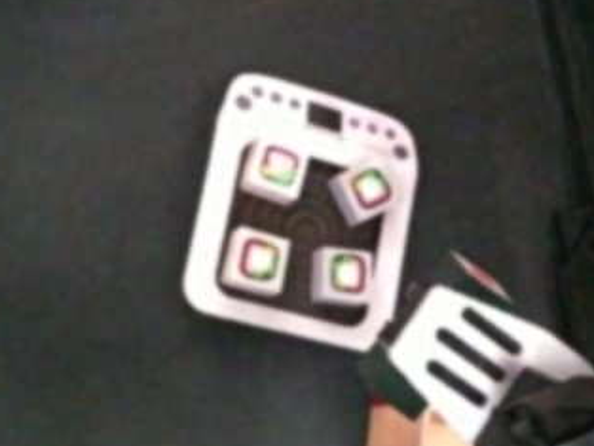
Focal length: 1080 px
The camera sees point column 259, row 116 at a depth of 0.76m.
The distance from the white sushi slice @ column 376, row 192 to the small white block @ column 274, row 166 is 0.08m.
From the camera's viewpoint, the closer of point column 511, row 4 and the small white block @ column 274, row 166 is the small white block @ column 274, row 166.
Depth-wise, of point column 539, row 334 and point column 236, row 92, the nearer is point column 539, row 334.
